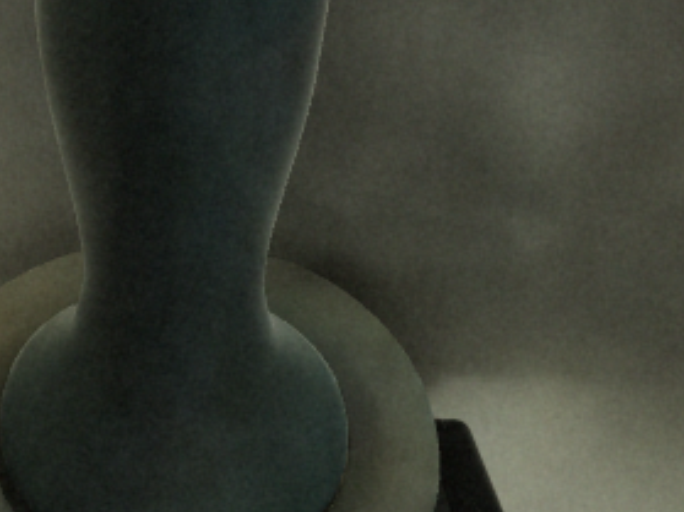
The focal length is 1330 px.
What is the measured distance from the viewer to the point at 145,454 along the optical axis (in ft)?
0.442

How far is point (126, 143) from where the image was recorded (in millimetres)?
104

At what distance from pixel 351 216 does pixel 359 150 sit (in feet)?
0.035

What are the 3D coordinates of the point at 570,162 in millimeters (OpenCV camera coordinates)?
(25, -11, 155)

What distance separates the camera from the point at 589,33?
143mm

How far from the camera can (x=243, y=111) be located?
10.2cm

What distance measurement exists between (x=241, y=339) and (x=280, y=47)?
0.040 metres

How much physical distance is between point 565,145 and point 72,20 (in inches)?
2.78

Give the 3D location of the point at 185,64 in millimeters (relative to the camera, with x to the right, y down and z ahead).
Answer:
(-11, -14, 96)

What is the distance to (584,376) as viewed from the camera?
180 mm

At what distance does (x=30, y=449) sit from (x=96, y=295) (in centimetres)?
2.2

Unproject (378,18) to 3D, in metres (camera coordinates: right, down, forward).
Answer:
(0.004, -0.026, 0.145)

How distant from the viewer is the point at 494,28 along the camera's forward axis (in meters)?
0.144

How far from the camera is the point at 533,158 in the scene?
0.510 feet

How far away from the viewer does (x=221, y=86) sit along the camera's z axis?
99 mm

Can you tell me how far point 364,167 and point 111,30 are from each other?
66 millimetres

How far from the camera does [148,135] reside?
0.335 ft
